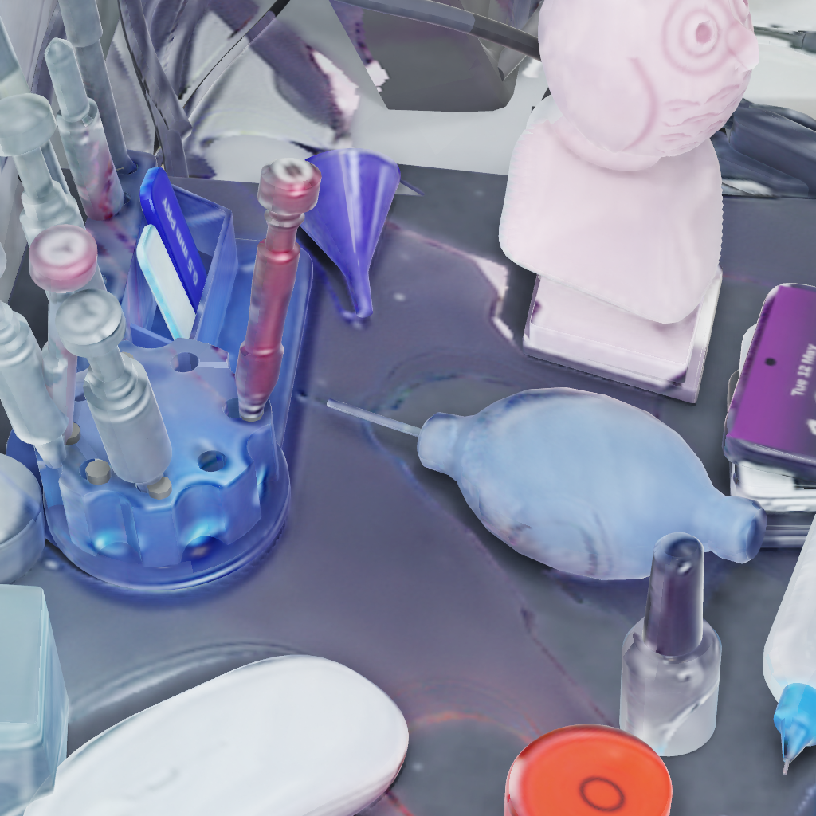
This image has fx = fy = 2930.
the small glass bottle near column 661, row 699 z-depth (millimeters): 796
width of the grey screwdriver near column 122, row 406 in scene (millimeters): 18
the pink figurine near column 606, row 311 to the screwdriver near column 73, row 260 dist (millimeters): 222
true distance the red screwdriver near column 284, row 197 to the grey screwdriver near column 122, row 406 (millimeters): 72
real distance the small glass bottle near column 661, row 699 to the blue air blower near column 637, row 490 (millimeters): 65
